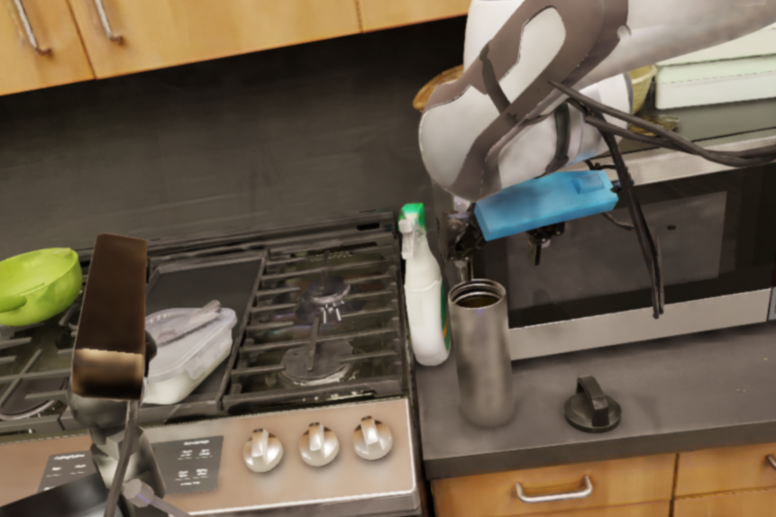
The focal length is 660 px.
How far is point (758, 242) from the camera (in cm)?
91.5
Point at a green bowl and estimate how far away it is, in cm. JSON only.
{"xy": [22, 278], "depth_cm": 129.2}
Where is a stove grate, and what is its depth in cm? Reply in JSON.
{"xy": [394, 355], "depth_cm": 93.5}
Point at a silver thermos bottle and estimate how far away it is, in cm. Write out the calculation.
Location: (493, 380)
Endpoints: (475, 279), (487, 427)
Span in pixels = √((487 - 475)² + (427 - 279)²) = 148 px
Real span ≈ 20.8 cm
Depth = focal length × real span / span in pixels = 660 × 20.8 / 148 = 92.8 cm
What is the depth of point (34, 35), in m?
0.905
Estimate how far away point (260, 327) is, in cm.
105.9
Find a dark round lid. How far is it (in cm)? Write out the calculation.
Location: (592, 403)
Endpoints: (574, 393), (610, 430)
Span in pixels = √((610 - 574)² + (430 - 393)²) = 52 px
Real span ≈ 7.0 cm
Depth = focal length × real span / span in pixels = 660 × 7.0 / 52 = 88.8 cm
